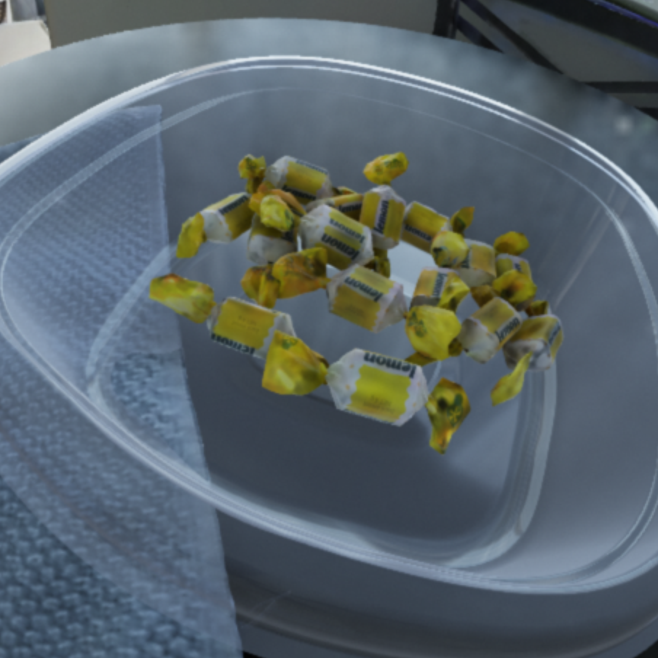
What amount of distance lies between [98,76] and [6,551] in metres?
0.361

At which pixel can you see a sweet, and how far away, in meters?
(435, 288), 0.139 meters

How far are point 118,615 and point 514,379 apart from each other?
115mm

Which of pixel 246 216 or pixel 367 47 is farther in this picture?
pixel 367 47

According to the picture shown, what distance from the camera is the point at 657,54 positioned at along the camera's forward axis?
45.1 centimetres

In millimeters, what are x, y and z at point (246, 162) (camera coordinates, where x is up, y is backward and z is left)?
(61, -157, 30)

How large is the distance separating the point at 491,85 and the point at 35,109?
0.388 meters

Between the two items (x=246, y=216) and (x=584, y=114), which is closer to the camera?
(x=246, y=216)

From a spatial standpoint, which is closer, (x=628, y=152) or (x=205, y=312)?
(x=205, y=312)

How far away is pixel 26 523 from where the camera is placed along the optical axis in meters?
0.083

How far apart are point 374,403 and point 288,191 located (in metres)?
0.089

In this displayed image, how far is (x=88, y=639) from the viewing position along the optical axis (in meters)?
0.070

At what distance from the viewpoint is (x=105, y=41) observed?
0.382 metres

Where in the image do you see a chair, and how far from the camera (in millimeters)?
(588, 19), 484 millimeters

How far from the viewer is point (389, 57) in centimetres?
37.8

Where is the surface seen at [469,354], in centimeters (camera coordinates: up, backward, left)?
(-0.8, -13.3, -4.3)

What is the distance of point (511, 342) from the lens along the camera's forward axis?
0.436 feet

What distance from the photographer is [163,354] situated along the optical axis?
121mm

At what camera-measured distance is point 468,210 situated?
162 millimetres
